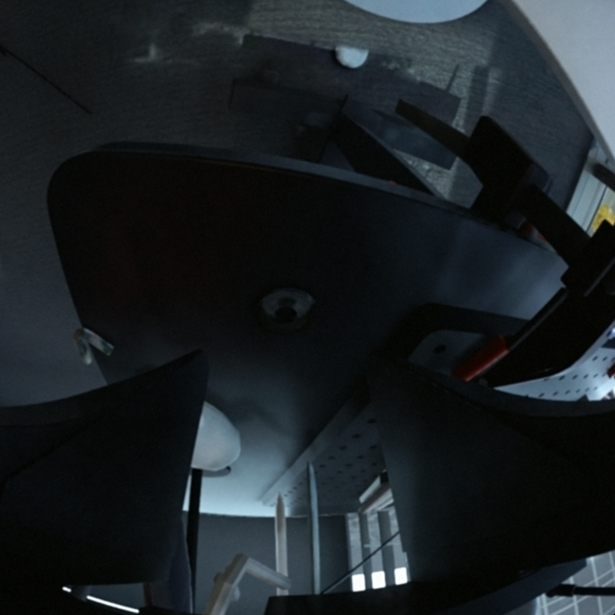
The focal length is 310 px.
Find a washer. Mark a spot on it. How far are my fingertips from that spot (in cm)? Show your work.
Where the fingertips would meet: pixel (287, 358), depth ≈ 11.2 cm
Washer: pixel (286, 326), depth ≈ 12.7 cm
Ahead = object depth - fingertip depth = 12.7 - 11.2 = 1.5 cm
Right of the fingertips ≈ 0.0 cm
Down from the fingertips ≈ -1.1 cm
Straight-line distance = √(ahead² + right² + down²) = √(1.5² + 0.0² + (-1.1)²) = 1.9 cm
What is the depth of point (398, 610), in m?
0.031
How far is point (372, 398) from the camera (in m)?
0.104
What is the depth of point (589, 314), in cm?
7.2
